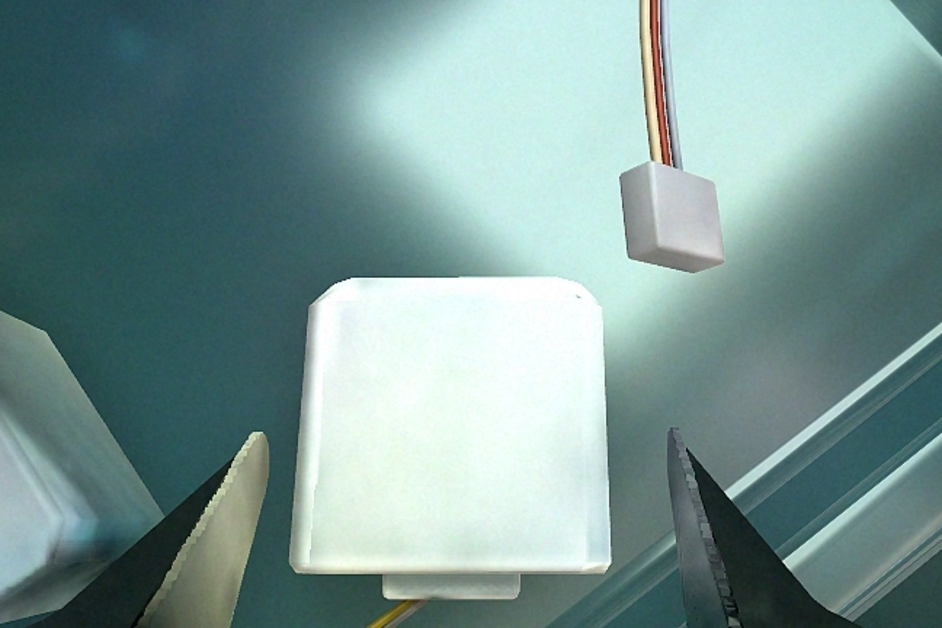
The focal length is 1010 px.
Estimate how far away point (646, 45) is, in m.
0.07
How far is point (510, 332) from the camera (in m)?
0.10
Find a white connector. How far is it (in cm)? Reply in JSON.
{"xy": [470, 436], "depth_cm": 9.6}
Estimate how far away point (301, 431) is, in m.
0.10
